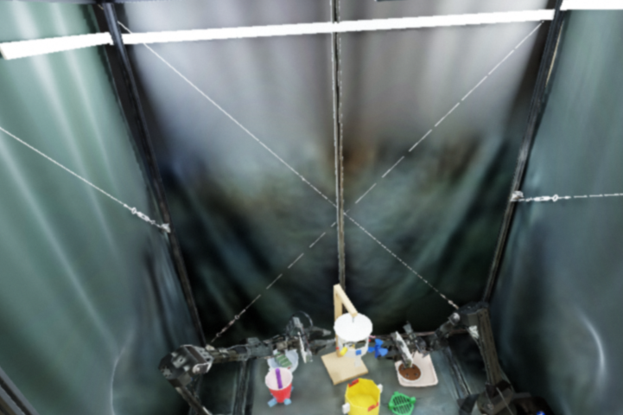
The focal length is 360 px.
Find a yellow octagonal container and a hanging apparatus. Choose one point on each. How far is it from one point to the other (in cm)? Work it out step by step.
Yellow octagonal container: at (359, 399), depth: about 137.6 cm
Hanging apparatus: at (350, 363), depth: about 150.4 cm
Offset across the image: about 9.9 cm
Depth offset = 150.4 - 137.6 = 12.8 cm
Total distance = sqrt(offset across the image^2 + depth offset^2) = sqrt(9.9^2 + 12.8^2) = 16.2 cm
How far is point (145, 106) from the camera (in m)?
1.054
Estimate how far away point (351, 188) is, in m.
1.227
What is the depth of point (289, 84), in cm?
104.7
